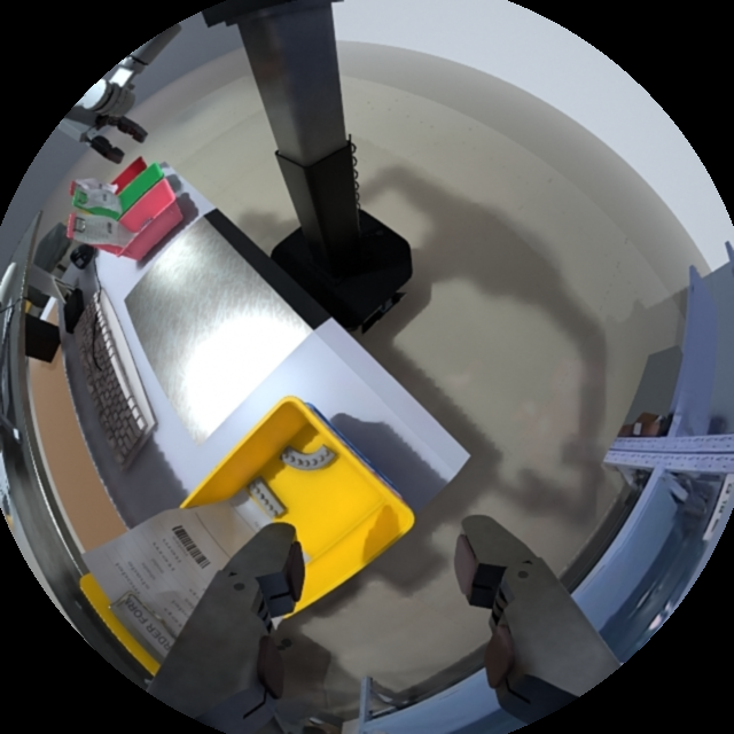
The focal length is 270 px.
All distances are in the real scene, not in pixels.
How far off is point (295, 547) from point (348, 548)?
140 mm

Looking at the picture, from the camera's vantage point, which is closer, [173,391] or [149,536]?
[149,536]

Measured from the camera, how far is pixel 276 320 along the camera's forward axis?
395mm

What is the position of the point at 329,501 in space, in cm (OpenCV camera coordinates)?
(-4.0, 14.5, 26.5)

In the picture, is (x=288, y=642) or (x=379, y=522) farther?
(x=288, y=642)

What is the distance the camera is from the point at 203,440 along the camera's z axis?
361 millimetres

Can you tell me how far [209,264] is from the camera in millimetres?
424

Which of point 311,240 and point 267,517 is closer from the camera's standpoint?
point 267,517

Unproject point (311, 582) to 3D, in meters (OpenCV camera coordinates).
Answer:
(-0.056, 0.217, 0.209)

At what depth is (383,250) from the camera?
994mm

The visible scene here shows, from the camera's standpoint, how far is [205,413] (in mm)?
370

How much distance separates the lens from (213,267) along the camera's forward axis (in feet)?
1.38

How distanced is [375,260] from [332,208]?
0.38 meters

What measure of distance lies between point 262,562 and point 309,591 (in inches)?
6.23

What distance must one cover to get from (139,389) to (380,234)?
0.98 meters

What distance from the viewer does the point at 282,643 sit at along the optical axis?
838 millimetres

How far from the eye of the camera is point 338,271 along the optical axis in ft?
3.03
